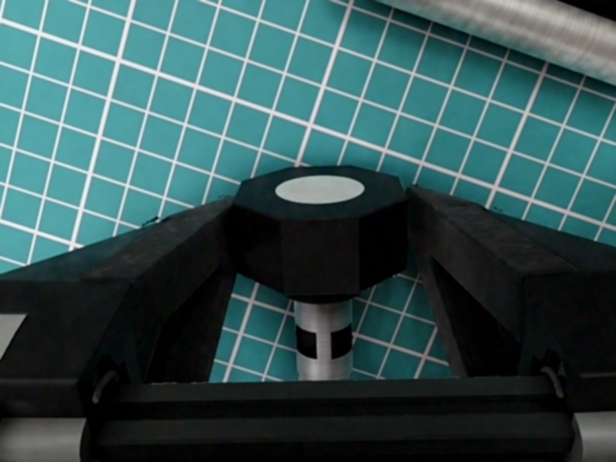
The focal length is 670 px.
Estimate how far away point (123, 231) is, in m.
0.178
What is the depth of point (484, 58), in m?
0.164
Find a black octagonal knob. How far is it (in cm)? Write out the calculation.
Position in the image: (348, 208)
Opposite edges: (240, 274), (402, 271)
Apparent size = sqrt((402 - 240)^2 + (274 - 271)^2) = 162 px
True size: about 3.6 cm
Distance from the camera = focal length * true size / apparent size = 670 * 3.6 / 162 = 14.9 cm
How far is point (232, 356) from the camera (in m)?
0.187
